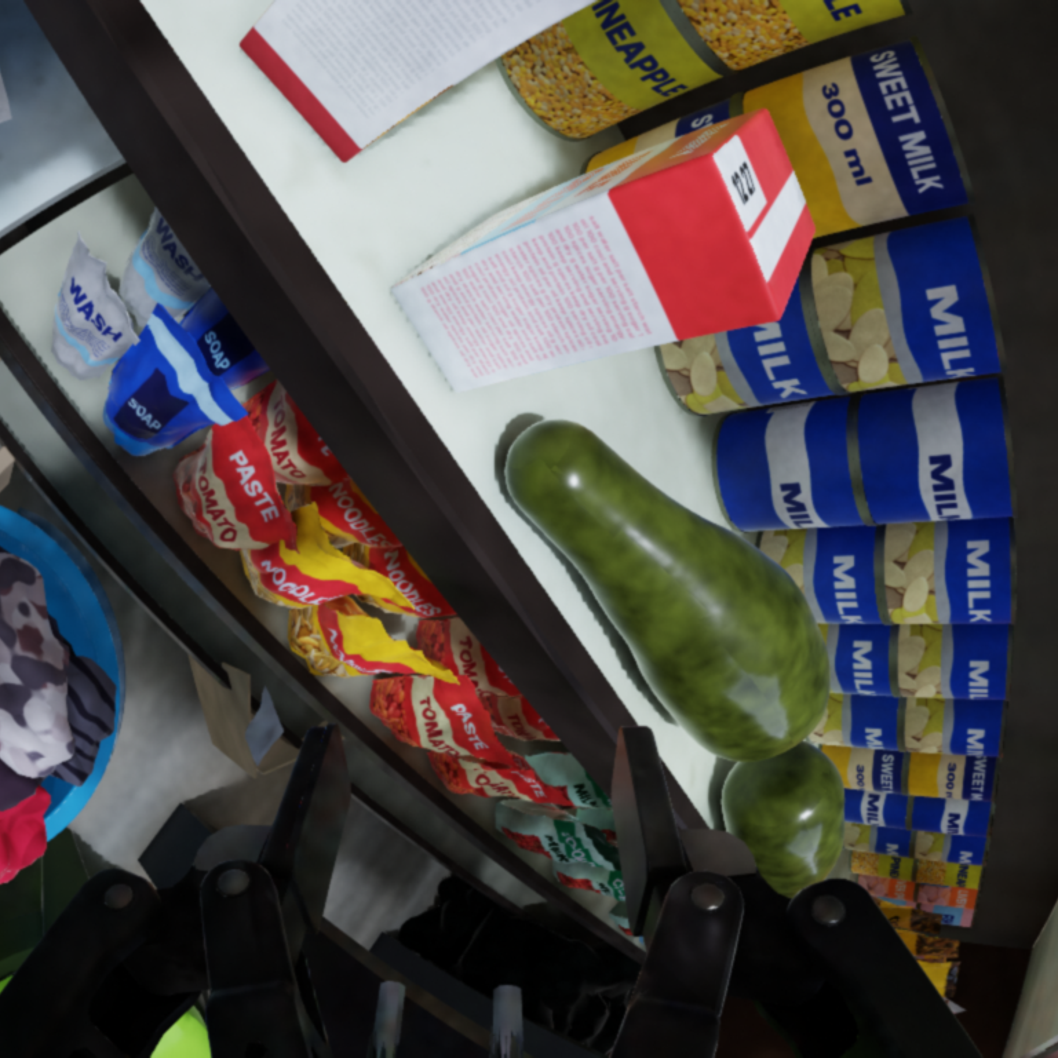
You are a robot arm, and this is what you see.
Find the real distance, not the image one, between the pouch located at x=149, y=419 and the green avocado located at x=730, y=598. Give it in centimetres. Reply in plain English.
Close to 31.7 centimeters.
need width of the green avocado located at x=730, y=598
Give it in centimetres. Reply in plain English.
Close to 5.5 centimeters.
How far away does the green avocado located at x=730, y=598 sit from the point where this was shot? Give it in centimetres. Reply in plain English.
I'd estimate 21.5 centimeters.
